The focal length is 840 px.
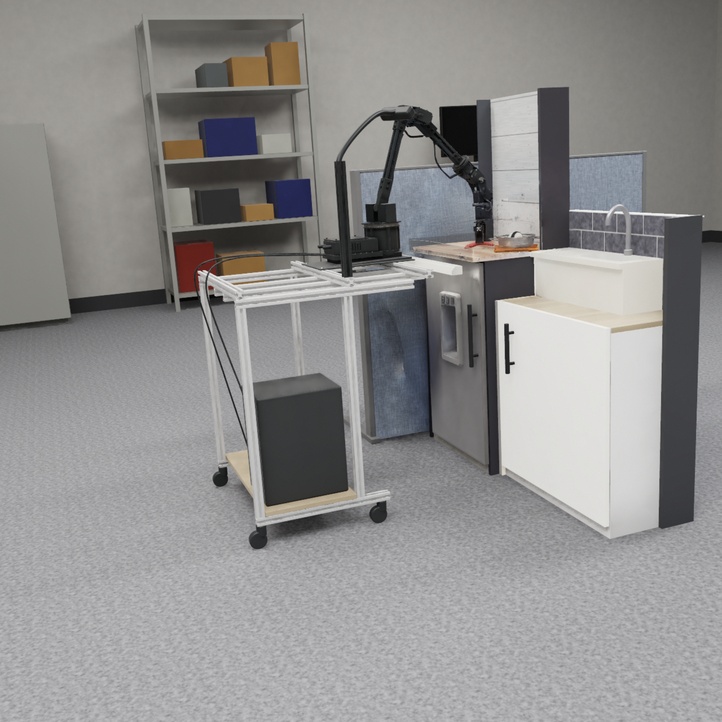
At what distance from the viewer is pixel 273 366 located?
3.743m

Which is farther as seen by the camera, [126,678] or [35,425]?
[35,425]

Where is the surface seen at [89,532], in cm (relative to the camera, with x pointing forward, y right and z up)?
(210.2, -67.5, -42.8)

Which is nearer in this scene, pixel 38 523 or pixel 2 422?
pixel 38 523

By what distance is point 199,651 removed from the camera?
5.084 ft

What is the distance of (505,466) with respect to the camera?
2277 millimetres

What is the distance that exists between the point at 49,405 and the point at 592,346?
7.541 ft

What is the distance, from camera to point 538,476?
2.120 m

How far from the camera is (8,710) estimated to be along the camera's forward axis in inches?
55.53

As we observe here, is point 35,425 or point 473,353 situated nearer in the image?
point 473,353

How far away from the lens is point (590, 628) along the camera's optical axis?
1542mm

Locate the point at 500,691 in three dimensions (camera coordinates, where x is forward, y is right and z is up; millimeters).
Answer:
(1378, 227, -539)

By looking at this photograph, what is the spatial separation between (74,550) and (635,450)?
1322 mm

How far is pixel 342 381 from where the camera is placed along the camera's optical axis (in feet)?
11.230

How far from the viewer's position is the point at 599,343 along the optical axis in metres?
1.806

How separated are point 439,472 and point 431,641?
33.59 inches

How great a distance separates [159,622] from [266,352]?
96.82 inches
